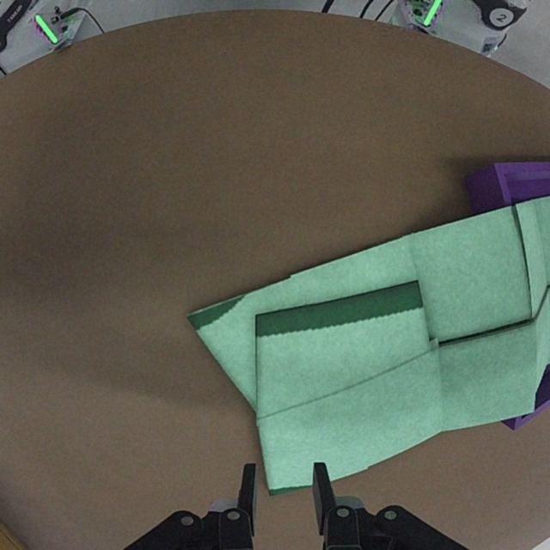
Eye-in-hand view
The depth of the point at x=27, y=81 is 0.179 meters.
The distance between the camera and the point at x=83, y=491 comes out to 0.190 meters.
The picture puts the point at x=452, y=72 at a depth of 0.186 meters.
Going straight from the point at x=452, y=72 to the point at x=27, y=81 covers 0.446 meters.
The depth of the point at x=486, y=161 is 0.188 meters.
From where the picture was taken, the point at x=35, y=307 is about 0.186 meters away.
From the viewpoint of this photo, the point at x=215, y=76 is 0.184 meters away.
